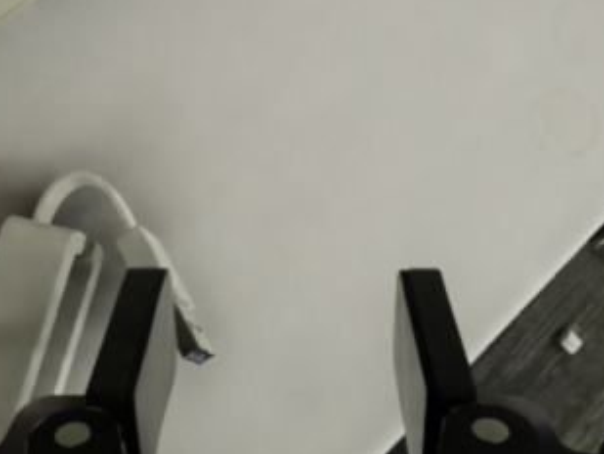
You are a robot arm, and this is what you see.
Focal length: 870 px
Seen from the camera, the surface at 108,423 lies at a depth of 5in.
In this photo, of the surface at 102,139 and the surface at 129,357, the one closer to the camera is the surface at 129,357.
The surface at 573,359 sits 62in from the camera.
